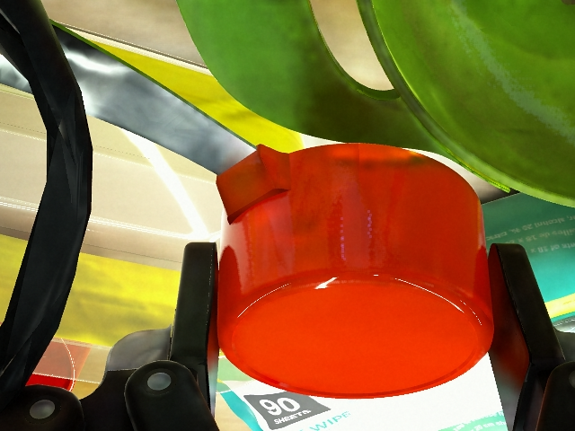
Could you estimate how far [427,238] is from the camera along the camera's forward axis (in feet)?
0.487

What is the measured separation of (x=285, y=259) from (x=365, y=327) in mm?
24

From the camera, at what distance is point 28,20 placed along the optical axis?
8.2 centimetres

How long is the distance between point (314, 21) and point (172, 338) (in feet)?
0.253

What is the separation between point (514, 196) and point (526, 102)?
98 mm

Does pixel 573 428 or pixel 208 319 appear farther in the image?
pixel 208 319

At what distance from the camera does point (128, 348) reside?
0.142 m

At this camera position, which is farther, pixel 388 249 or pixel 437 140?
pixel 437 140

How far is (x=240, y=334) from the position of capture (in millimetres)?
162

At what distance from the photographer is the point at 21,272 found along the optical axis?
125mm

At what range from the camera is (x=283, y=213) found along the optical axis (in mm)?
153

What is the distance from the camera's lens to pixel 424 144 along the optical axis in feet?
0.625

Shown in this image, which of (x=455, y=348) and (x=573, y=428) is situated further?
(x=455, y=348)

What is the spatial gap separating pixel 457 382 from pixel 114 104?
241 mm

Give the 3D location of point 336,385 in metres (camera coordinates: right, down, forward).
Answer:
(0.012, 0.041, 0.182)

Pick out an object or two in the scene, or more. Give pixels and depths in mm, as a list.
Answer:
- red measuring cup [360, 270]: 141 mm

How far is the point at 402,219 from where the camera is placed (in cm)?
14.9

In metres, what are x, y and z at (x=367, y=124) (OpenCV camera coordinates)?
(0.020, -0.023, 0.188)
